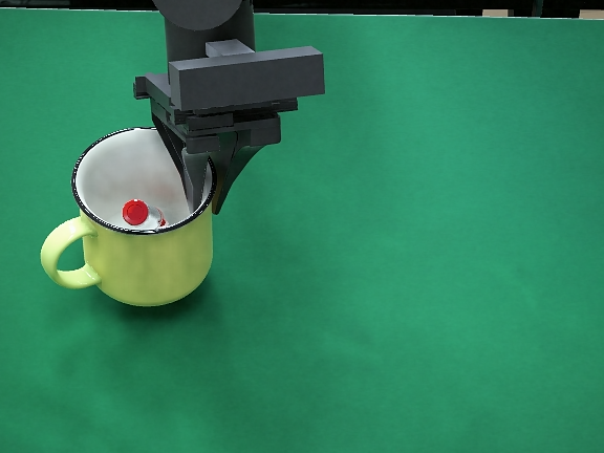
How far are the marker at (134, 211) and the spot at pixel (574, 191) from each other in m? Answer in JSON. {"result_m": 0.37}
Tell me how far into the scene the marker at (134, 211) sits, measured from the camera. Give it in m. Answer in JSON. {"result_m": 1.50}
Quick one: the spot at pixel (574, 191) or the spot at pixel (195, 126), which is farther out from the camera? Answer in JSON. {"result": "spot at pixel (574, 191)"}
